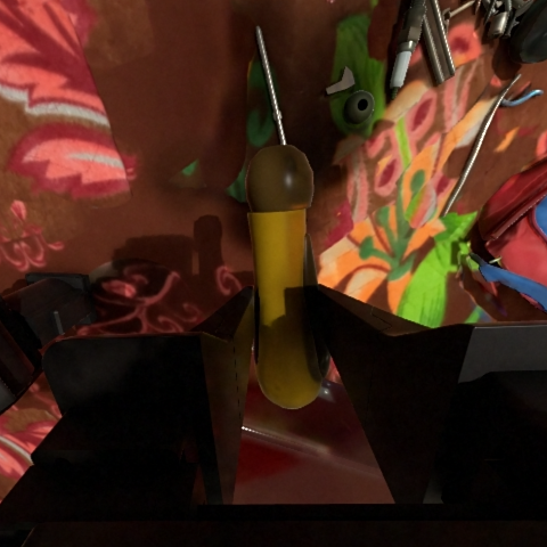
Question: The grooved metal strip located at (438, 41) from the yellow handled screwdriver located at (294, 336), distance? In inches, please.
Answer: 10.3 in

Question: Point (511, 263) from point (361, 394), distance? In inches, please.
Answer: 11.0 in

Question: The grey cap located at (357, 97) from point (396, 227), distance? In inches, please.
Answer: 5.1 in

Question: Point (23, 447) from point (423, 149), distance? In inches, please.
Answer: 26.5 in

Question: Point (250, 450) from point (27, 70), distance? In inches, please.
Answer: 15.4 in

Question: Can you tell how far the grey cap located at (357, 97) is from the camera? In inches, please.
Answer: 6.8 in

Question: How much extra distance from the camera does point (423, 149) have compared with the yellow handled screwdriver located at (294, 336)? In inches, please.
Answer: 4.3 in

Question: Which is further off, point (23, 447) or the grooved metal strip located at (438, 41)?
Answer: point (23, 447)

